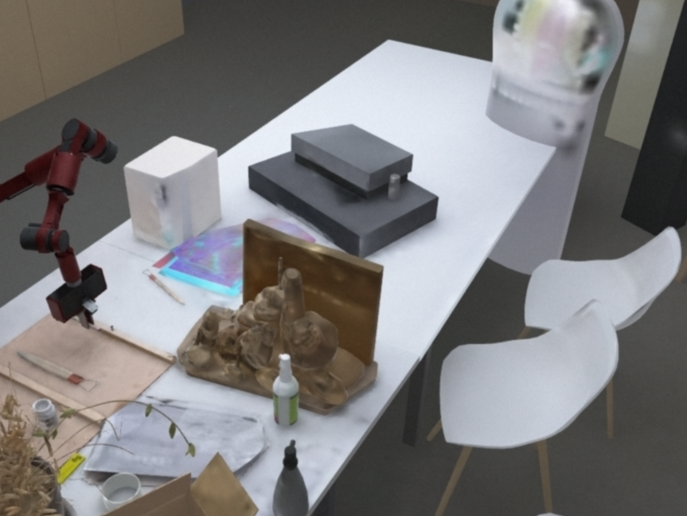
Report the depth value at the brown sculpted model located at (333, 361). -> Approximately 202 centimetres.
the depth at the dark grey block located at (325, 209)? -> Approximately 264 centimetres.
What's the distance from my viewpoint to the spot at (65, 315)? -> Approximately 203 centimetres.
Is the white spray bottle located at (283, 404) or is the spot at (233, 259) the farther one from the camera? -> The spot at (233, 259).
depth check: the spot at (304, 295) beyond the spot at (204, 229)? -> No.
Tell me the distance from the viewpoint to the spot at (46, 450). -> Approximately 186 centimetres.
